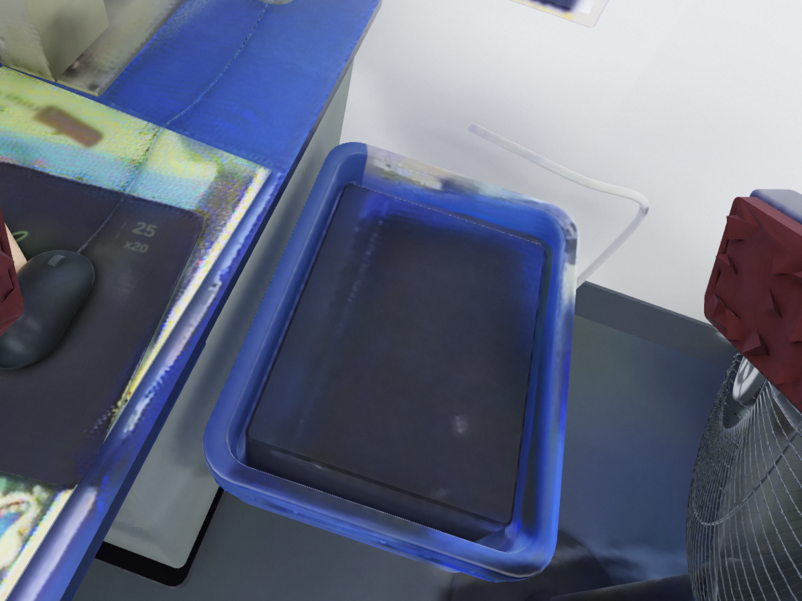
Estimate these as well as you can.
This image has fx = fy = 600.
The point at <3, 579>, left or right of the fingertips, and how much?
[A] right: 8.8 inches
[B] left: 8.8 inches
B
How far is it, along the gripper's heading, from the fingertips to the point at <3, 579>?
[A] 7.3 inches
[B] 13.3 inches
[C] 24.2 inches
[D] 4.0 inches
A
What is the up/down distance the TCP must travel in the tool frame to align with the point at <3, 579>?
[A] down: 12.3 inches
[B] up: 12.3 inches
A
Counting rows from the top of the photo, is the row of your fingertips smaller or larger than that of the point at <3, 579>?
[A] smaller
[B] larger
A
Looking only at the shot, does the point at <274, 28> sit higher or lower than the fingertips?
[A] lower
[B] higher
B
